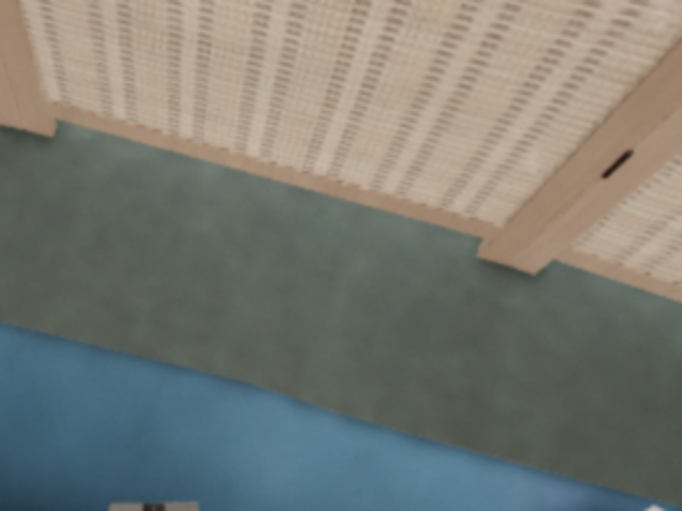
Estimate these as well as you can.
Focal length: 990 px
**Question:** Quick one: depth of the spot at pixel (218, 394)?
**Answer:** 0.204 m

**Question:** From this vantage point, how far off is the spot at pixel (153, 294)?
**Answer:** 0.974 m

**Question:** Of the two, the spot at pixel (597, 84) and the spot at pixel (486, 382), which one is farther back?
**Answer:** The spot at pixel (486, 382)

